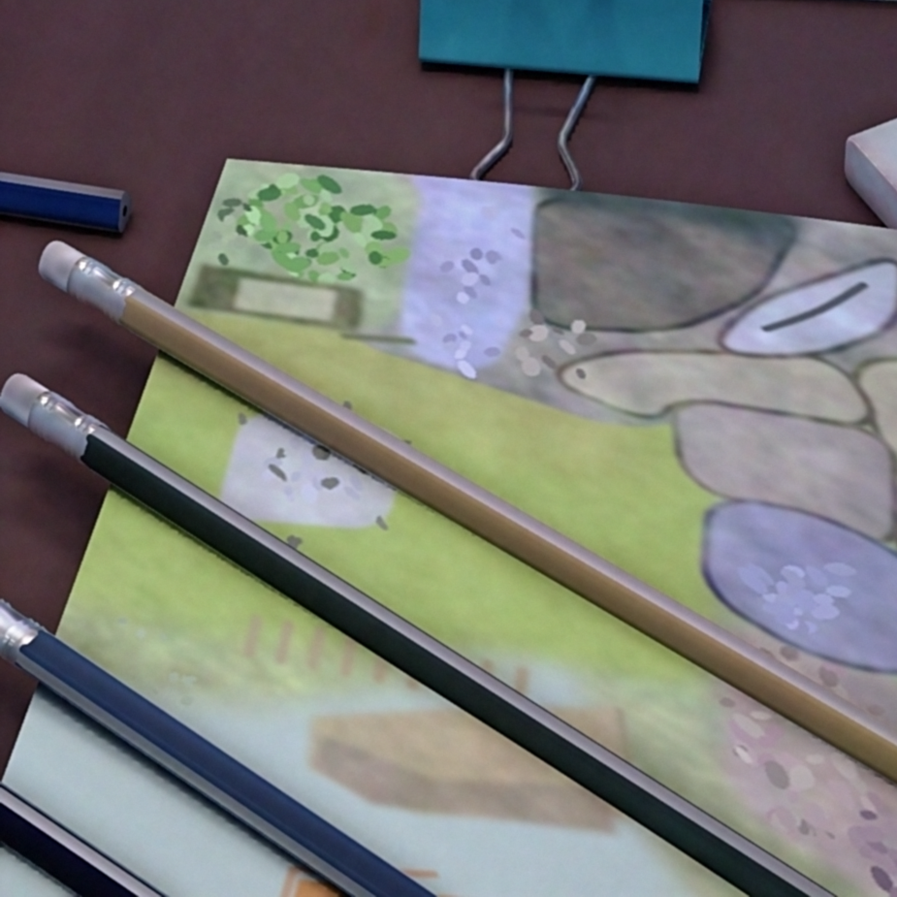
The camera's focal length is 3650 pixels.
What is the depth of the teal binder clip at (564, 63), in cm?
65.2
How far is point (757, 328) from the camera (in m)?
0.58
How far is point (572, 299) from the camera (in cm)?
58.4
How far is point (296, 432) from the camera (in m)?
0.57
